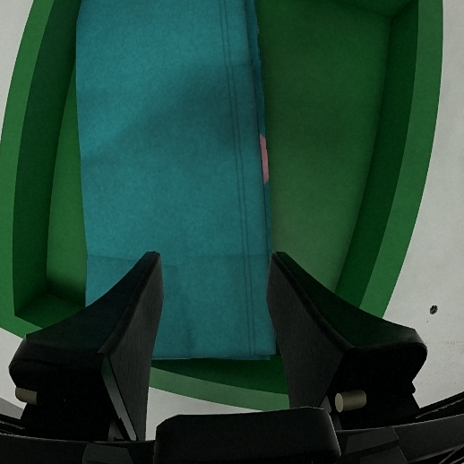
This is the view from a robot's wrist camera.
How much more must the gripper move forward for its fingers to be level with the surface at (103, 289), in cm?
7.8 cm
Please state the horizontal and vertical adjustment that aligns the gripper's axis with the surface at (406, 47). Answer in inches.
right: 5.5 in / up: 4.3 in
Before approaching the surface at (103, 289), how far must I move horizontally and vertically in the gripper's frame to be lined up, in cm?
left: 8.3 cm / down: 7.4 cm
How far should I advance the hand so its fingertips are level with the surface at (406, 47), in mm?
99 mm
